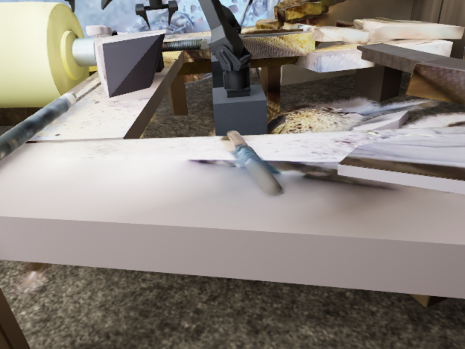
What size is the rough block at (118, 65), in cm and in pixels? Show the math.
Actual size ≈ 17.5 cm
Opposite edges: (97, 68), (157, 60)
Apparent size = sqrt((157 - 97)^2 + (68 - 60)^2) = 61 px
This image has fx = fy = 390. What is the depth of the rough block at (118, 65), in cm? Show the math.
Distance = focal length * actual size / apparent size = 390 * 17.5 / 61 = 111.9 cm
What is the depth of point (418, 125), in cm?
167.6
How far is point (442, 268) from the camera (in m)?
0.513
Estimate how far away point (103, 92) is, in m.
1.154
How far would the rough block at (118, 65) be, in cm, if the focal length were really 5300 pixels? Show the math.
Distance = focal length * actual size / apparent size = 5300 * 17.5 / 61 = 1520.5 cm
